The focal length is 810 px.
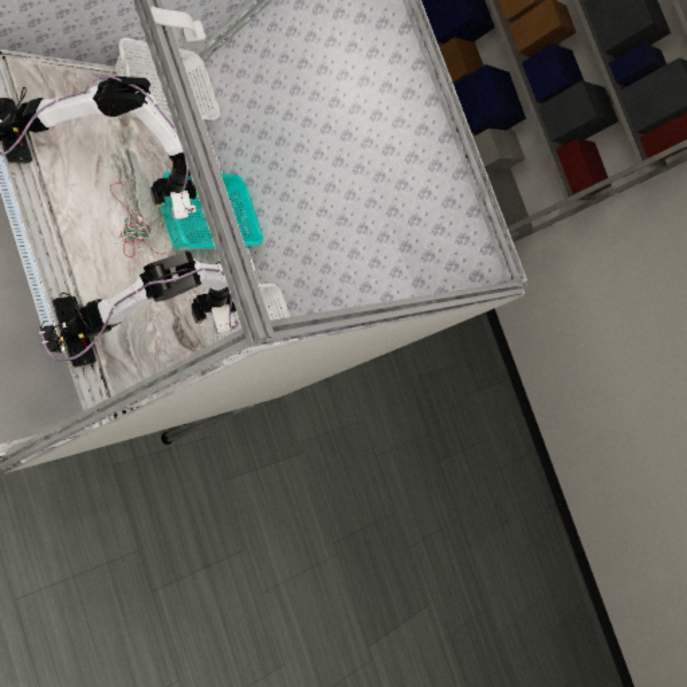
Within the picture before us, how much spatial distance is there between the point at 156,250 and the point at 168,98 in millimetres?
1169

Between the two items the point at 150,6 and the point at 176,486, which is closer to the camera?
the point at 150,6

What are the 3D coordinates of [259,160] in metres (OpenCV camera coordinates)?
(-0.290, -0.633, 2.788)

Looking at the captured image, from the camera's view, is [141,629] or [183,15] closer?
[183,15]

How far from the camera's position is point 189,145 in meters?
1.430

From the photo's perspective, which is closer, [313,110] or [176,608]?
[313,110]

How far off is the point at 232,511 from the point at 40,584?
2.910 feet

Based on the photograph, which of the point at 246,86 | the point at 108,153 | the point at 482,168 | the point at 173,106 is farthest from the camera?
the point at 246,86

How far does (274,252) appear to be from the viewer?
110.46 inches

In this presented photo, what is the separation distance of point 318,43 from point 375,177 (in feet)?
1.566

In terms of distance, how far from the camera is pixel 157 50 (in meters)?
1.450

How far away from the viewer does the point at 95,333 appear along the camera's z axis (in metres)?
2.172

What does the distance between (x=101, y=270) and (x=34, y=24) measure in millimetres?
755

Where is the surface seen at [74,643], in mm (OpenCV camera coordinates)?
(-926, 1032, 2777)

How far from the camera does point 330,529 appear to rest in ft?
12.506

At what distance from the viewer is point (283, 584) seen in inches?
138.09

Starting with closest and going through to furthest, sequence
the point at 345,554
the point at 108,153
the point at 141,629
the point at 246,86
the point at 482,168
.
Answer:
1. the point at 482,168
2. the point at 108,153
3. the point at 246,86
4. the point at 141,629
5. the point at 345,554

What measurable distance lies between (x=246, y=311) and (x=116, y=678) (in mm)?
2014

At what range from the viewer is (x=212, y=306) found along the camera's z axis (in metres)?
2.361

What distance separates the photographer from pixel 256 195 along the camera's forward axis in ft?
9.250

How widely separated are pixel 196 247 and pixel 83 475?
3.429 ft

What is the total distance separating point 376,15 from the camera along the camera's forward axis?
2.410 m

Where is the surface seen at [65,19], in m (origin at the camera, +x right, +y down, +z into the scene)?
(-0.834, -0.970, 2.416)
